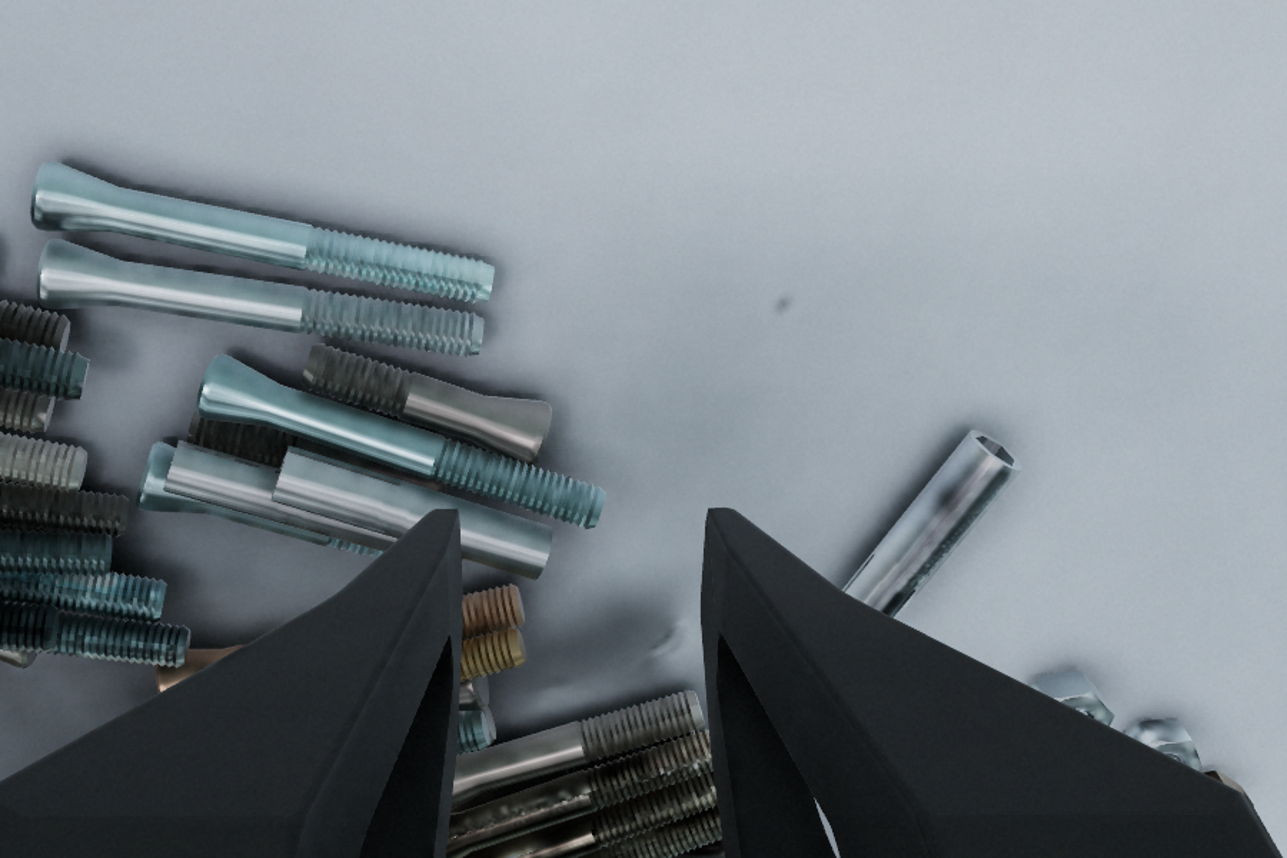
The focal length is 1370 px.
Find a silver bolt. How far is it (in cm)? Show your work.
Position in the image: (428, 329)
Edges: (37, 271), (483, 323)
Apparent span = sqrt((483 - 37)^2 + (323 - 271)^2) = 449 px
Physical span ≈ 6.7 cm
Distance from the camera = focal length * physical span / apparent span = 1370 * 6.7 / 449 = 20.4 cm
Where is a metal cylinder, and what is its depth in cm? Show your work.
Position in the image: (479, 525)
Edges: (280, 473), (548, 554)
Apparent span = sqrt((548 - 280)^2 + (554 - 473)^2) = 280 px
Physical span ≈ 4.4 cm
Distance from the camera = focal length * physical span / apparent span = 1370 * 4.4 / 280 = 21.5 cm
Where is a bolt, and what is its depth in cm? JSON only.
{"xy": [13, 501], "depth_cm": 22.1}
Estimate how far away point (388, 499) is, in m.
0.213
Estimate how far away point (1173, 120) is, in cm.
20.9
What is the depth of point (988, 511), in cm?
24.2
